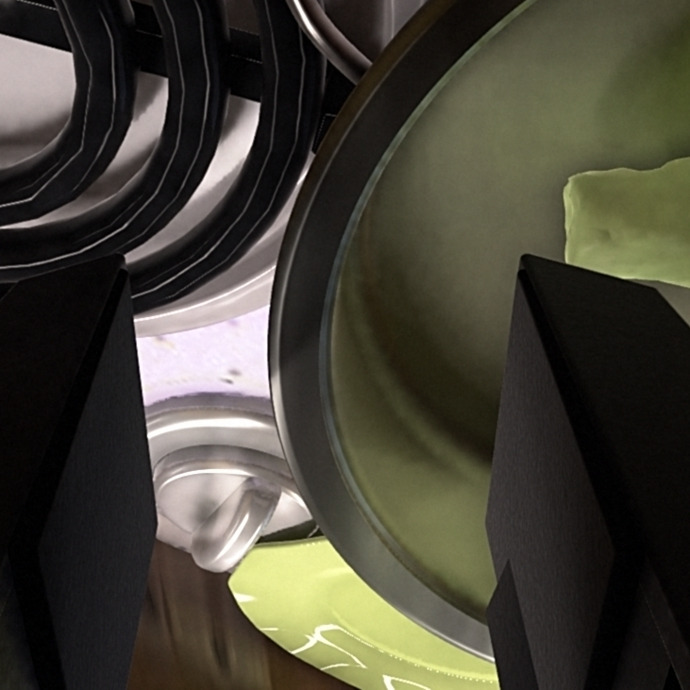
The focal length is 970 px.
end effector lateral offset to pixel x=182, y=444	2.5 cm to the left
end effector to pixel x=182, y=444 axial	7.7 cm
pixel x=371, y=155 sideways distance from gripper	0.4 cm to the right
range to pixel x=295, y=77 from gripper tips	3.7 cm
